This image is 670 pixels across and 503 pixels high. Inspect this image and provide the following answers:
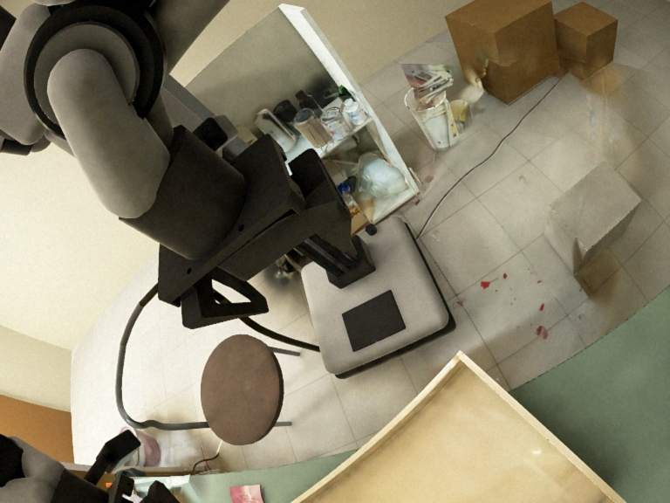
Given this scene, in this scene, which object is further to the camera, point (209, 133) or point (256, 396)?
point (256, 396)

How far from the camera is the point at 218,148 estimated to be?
0.21 meters

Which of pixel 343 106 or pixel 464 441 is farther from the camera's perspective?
pixel 343 106

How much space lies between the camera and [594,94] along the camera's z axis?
108.3 cm

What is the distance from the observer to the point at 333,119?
0.92m

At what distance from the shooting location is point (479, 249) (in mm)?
1151

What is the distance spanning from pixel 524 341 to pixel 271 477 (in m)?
0.94

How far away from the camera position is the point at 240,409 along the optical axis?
83.1cm

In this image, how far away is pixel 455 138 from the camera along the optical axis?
138.1 centimetres

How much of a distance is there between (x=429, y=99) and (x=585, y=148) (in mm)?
743

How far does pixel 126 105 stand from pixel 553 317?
3.934 ft

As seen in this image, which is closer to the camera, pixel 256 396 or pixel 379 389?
pixel 256 396

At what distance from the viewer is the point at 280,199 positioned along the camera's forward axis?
14.3 centimetres

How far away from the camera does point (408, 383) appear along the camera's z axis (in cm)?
107.9

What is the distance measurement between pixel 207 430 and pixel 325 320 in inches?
40.05

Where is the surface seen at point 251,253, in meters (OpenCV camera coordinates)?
(-0.043, 0.001, 0.159)

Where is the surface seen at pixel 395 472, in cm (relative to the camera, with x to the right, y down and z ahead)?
(6.4, 23.4, 27.6)
